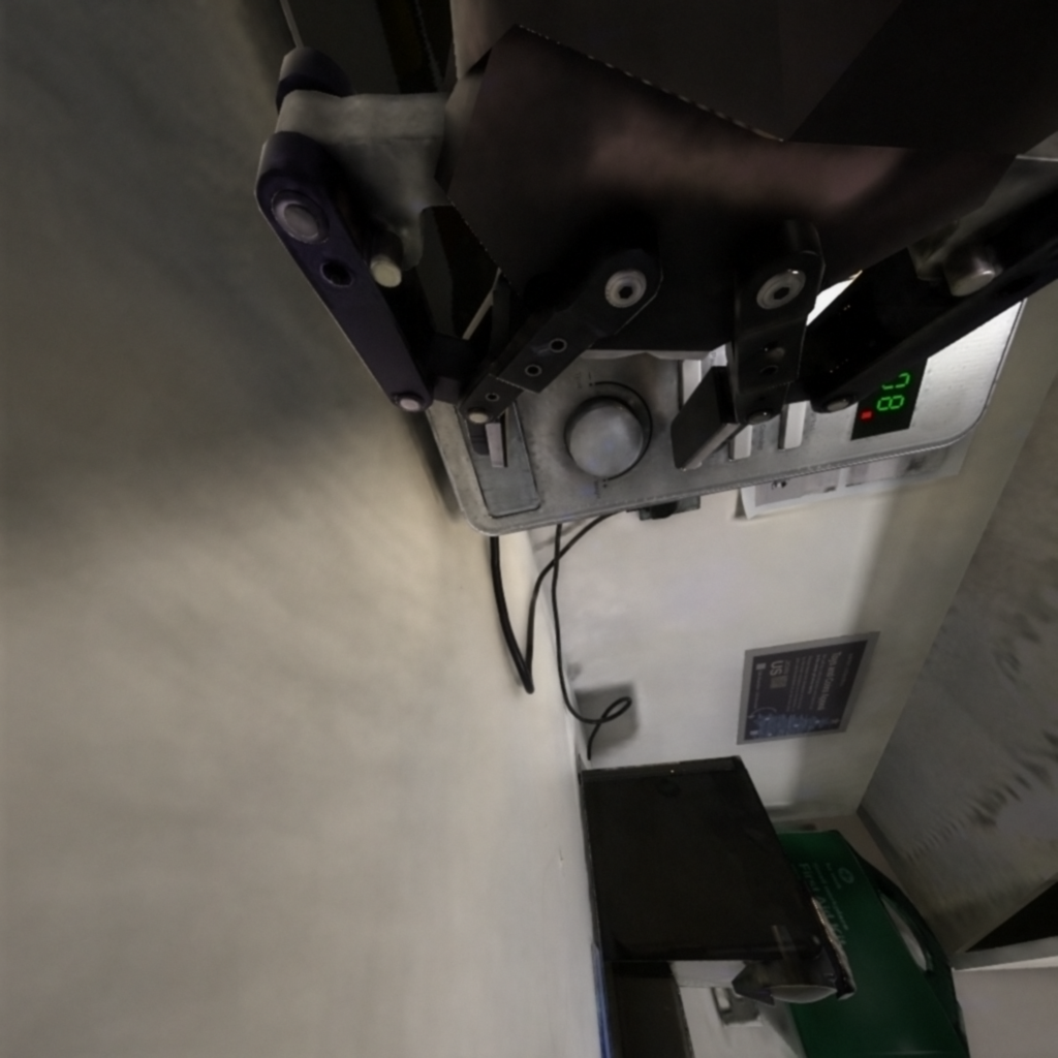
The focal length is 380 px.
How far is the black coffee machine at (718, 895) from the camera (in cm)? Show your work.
Physical span ≈ 25.3 cm
Edge pixels: (595, 910), (809, 885)
Span in pixels = √((809 - 595)² + (910 - 885)²) = 215 px
Depth = focal length × physical span / span in pixels = 380 × 25.3 / 215 = 44.7 cm
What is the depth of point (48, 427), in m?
0.052
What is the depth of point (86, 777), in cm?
4.9
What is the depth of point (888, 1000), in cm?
69.9
